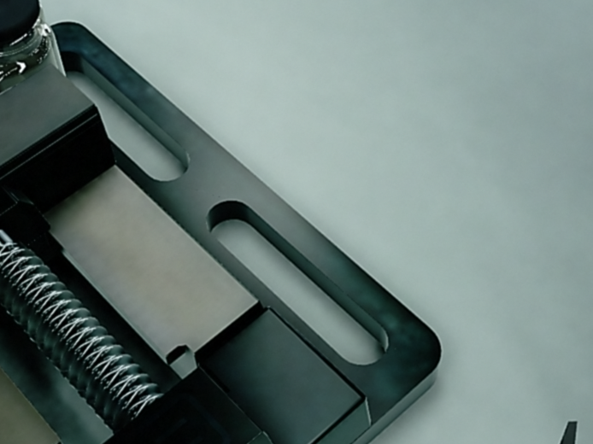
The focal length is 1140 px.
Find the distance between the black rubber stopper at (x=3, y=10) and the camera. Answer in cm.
Its depth is about 26.0 centimeters.
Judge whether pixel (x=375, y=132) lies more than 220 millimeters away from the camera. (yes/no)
yes
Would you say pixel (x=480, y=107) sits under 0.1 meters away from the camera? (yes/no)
no
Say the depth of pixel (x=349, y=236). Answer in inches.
The depth is 11.6 inches.
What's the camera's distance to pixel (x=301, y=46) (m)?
About 0.332 meters from the camera.
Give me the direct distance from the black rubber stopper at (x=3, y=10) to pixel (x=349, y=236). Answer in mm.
That's roughly 103 millimeters.
